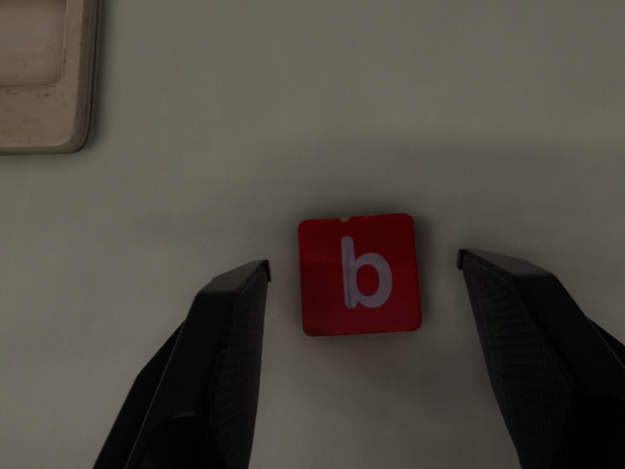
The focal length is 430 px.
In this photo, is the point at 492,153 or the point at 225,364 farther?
the point at 492,153

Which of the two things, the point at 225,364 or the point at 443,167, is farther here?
the point at 443,167

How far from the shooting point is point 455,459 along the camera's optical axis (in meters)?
0.118

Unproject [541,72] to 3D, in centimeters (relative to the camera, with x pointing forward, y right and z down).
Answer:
(13.1, 7.1, -5.0)

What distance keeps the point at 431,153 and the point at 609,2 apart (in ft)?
0.243

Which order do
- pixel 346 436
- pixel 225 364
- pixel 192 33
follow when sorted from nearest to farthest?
pixel 225 364 < pixel 346 436 < pixel 192 33

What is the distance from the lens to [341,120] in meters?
0.134

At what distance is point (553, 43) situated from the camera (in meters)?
0.132

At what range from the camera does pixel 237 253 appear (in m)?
0.130

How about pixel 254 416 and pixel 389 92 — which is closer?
pixel 254 416

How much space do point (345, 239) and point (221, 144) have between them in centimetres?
5.0

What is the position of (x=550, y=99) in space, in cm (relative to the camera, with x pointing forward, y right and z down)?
(13.0, 7.2, -4.1)

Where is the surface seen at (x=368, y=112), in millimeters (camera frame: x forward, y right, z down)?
(133, 17, -38)

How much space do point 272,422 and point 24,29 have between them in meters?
0.147

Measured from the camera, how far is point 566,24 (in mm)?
133

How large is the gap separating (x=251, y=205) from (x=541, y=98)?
9.4 centimetres

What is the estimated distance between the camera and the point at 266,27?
5.50 inches

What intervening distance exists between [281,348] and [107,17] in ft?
0.397

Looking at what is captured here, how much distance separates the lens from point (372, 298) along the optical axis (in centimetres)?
11.6

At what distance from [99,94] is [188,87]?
0.029m

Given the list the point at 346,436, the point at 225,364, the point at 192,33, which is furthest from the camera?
the point at 192,33

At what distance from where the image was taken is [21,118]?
133 mm

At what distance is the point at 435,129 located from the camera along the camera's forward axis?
0.131 metres
